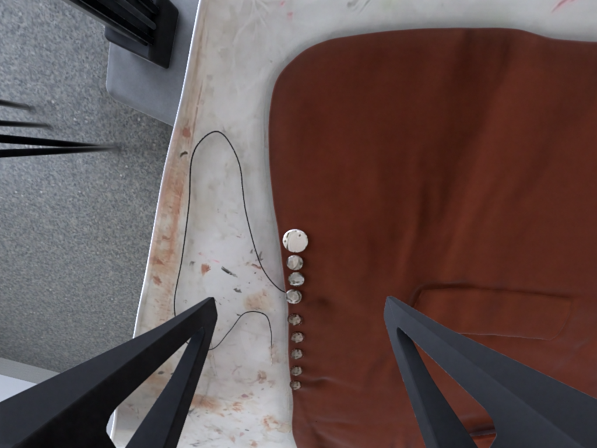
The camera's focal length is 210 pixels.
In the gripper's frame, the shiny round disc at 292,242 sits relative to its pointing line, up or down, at 0.009 meters up.
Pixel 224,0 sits 0.174 meters from the gripper's fingertips.
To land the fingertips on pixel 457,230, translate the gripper 0.120 meters right, 0.018 meters up and 0.061 meters forward.
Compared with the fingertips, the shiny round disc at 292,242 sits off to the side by 0.006 meters left.
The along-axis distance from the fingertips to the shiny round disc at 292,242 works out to 0.057 meters.
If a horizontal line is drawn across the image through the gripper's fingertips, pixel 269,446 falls below it.
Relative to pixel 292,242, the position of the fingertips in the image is lower.
